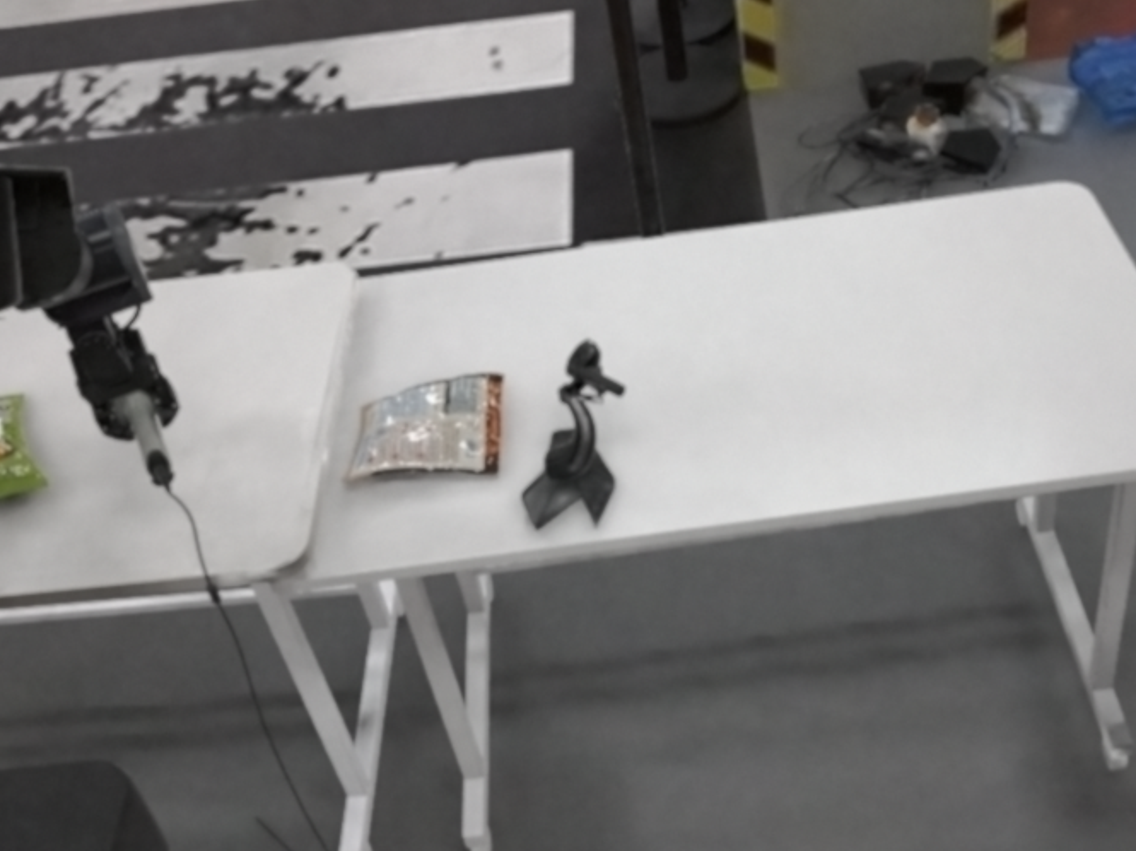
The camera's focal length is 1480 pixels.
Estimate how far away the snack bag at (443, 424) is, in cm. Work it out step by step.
Real span ≈ 19.8 cm
Endpoints: (358, 429), (502, 422)
Span in the image = √((502 − 358)² + (429 − 422)²) = 144 px
Depth = focal length × real span / span in the image = 1480 × 19.8 / 144 = 203.5 cm
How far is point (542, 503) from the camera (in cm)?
180.8
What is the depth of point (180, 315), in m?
2.13
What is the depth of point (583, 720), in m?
2.45
